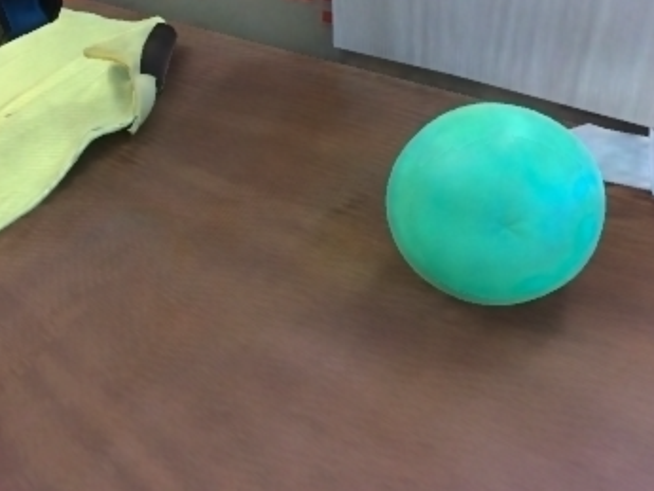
Query: Depth reading at the green toy?
Result: 0.122 m or so.
Query: The green toy: how wide?
Result: It's about 0.039 m across.
